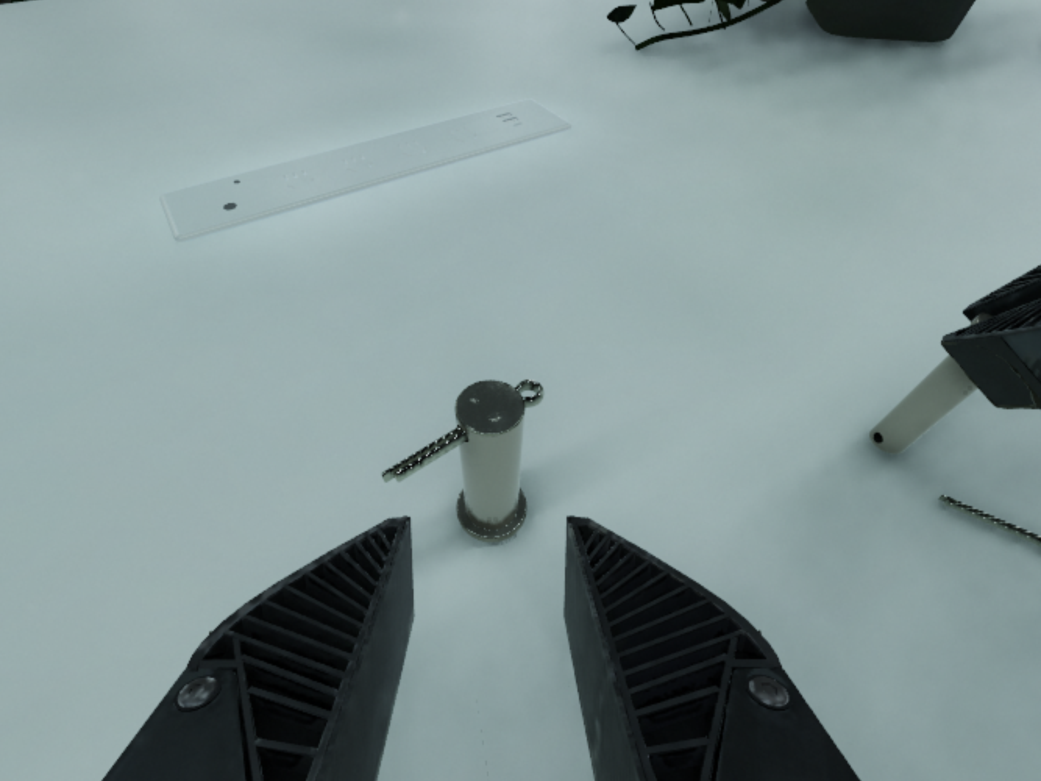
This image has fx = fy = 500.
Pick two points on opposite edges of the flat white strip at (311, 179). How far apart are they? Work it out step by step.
Real size ≈ 28.7 cm
Opposite edges: (167, 219), (554, 114)
Size in the image = √((554 - 167)² + (219 - 114)²) = 401 px
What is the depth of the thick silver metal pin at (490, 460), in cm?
15.0
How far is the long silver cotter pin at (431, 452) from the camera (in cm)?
13.2
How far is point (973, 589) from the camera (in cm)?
17.1
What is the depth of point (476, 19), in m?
0.55
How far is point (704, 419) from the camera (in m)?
0.22
